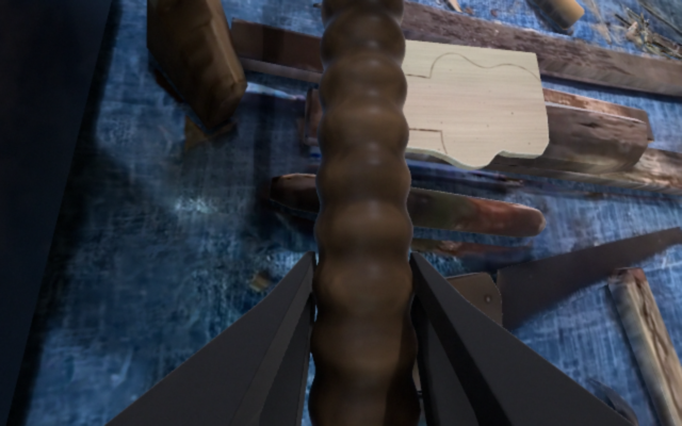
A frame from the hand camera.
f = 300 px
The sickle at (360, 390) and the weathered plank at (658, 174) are 57.6 cm apart.
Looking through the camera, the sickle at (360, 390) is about 8.1 cm away.
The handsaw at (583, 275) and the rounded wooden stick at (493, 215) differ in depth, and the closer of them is the rounded wooden stick.
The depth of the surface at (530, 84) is 34.2 cm.
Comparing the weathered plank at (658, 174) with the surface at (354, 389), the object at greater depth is the weathered plank at (658, 174).
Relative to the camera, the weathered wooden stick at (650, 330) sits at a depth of 35.6 cm.
